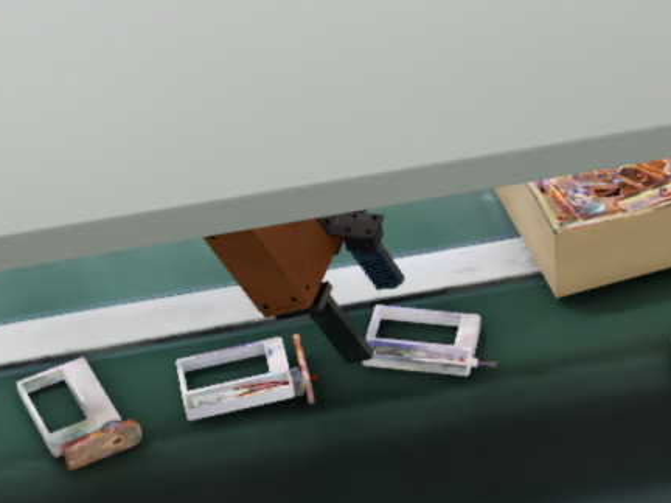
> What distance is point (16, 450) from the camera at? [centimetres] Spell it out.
one hundred seventy-seven centimetres
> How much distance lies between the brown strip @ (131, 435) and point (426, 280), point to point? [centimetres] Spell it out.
twenty-eight centimetres
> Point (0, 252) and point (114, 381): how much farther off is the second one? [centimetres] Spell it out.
fifty-nine centimetres
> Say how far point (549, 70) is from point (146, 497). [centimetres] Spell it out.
fifty-eight centimetres
